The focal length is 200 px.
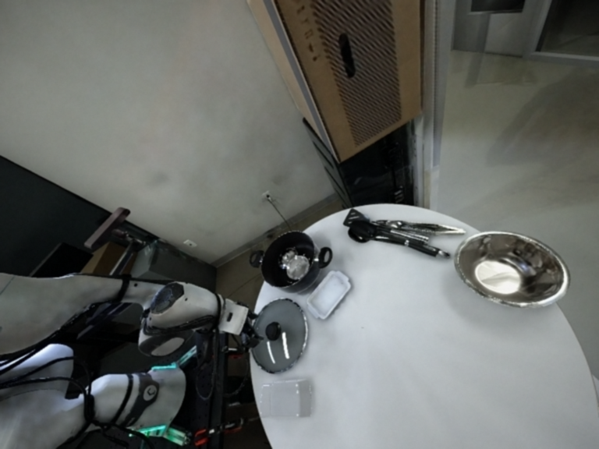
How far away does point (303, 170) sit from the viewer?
165.8 cm

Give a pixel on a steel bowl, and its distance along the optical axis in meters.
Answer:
(498,256), 0.560 meters

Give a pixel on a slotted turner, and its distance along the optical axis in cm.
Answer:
[388, 230], 74.0 cm

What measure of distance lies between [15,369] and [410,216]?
3.630 ft

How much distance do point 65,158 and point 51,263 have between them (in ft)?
3.475

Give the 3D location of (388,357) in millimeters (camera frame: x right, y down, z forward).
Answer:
(250, 375, 558)

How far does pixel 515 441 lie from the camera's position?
0.395 m

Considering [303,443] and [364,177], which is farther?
[364,177]

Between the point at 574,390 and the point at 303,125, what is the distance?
153.8 centimetres

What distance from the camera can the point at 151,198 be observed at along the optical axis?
151.8cm

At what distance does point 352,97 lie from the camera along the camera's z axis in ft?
2.109

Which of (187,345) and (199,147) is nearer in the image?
(187,345)

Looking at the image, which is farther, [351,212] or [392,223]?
[351,212]

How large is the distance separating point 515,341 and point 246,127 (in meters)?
1.534

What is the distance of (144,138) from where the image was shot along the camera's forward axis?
1234 millimetres

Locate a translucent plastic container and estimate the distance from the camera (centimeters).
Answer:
[288,401], 55.7 centimeters

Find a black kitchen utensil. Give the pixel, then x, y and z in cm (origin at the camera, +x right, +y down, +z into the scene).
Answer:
[359, 225], at (24.2, 0.5, 80.1)

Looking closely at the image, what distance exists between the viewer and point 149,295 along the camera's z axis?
1.613 ft

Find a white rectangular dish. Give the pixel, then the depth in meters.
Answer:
(321, 306), 0.721 meters

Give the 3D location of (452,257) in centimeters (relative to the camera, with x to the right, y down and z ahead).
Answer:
(47.8, 10.3, 61.7)

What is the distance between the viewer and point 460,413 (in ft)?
1.462

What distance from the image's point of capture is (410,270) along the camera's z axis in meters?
0.653
